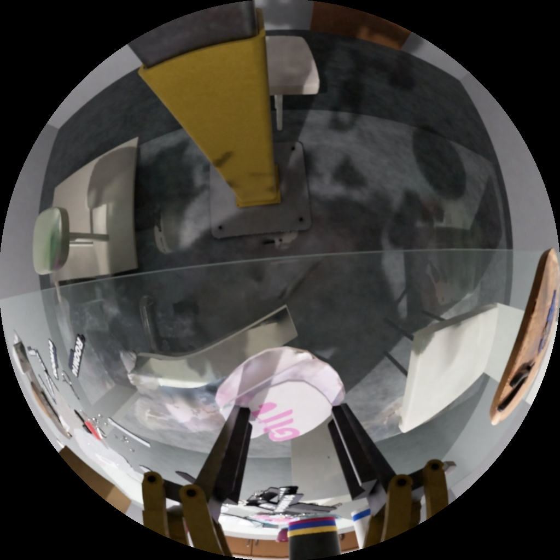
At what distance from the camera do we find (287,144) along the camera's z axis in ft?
2.497

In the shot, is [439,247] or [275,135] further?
[439,247]

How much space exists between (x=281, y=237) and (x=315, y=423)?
0.798 meters

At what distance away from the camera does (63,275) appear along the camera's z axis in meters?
0.861

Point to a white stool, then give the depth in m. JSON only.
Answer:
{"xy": [302, 78], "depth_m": 0.366}

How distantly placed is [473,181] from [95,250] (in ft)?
8.791

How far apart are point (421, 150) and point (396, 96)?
460 millimetres

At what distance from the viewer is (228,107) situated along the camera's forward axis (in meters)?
0.208

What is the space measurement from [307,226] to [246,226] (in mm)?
267

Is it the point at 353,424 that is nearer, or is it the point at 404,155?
the point at 353,424

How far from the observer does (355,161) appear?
2.619ft

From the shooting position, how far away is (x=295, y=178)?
786 mm

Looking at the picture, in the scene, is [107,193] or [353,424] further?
[107,193]

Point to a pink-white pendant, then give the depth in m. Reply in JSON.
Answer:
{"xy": [307, 368], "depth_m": 0.107}

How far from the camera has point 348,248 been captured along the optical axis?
858mm

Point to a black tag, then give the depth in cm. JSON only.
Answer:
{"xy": [81, 339], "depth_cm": 11.1}

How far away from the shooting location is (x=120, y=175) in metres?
0.779

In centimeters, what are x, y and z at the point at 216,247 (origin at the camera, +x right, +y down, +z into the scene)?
(-29.3, -15.1, 85.9)

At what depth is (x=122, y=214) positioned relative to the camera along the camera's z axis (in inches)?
32.01

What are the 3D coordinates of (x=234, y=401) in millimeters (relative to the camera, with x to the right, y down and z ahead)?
(-31, 82, 111)
